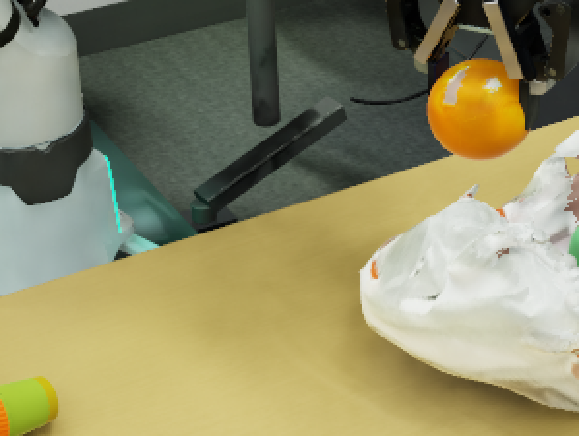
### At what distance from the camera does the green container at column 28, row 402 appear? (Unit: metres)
1.55 meters

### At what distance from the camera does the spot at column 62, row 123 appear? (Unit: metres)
1.82 meters

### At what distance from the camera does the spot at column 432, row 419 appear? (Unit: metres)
1.57 meters

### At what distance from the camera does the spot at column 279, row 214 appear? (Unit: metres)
1.83 meters

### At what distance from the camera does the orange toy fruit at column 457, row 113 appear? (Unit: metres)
1.45 meters

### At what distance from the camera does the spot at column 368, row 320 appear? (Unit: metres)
1.57 meters

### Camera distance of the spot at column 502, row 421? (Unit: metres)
1.56 meters

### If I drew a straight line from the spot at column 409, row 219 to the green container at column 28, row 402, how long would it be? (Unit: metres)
0.42 meters

